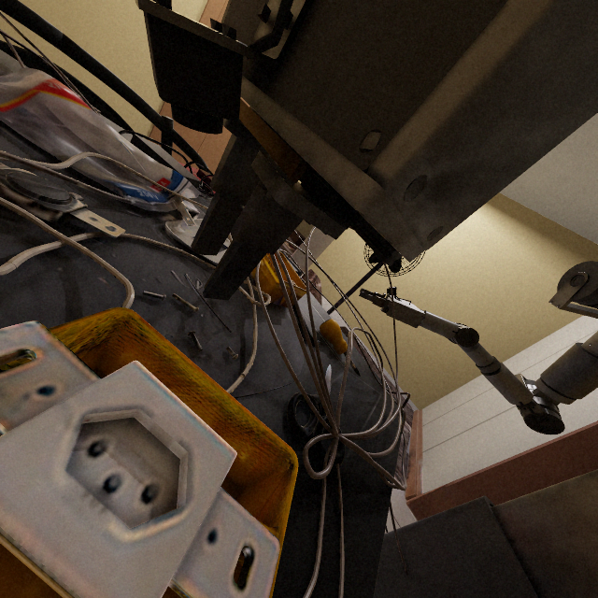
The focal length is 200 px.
Question: From the camera, how far is the grey wire coil at (353, 447)?
a) 162 millimeters
b) 35 millimeters
c) 98 millimeters
d) 59 millimeters
Answer: a) 162 millimeters

Question: what is the distance from camera to the surface at (360, 573) minus the distance to the surface at (207, 396)
a) 28 millimeters
b) 50 millimeters
Answer: a) 28 millimeters

Question: Please compare the surface at (257, 214) and the surface at (335, 361) and say which is nearer to the camera.
a) the surface at (257, 214)
b) the surface at (335, 361)
Answer: a) the surface at (257, 214)

Question: Is the surface at (285, 114) at a shallower depth than the surface at (263, 320)?
a) No
b) Yes
Answer: b) Yes

Question: From this vantage point, how far off is the surface at (588, 514)?
a) 219 millimeters
b) 148 millimeters
c) 68 millimeters
d) 100 millimeters
Answer: a) 219 millimeters

Question: Please give distance of the surface at (285, 114) from the grey wire coil at (353, 447).
a) 126 millimeters
b) 571 millimeters
c) 345 millimeters
d) 209 millimeters
Answer: d) 209 millimeters

Question: Now find how far the surface at (360, 573) is from the surface at (263, 320).
a) 436 millimeters
b) 201 millimeters
Answer: b) 201 millimeters

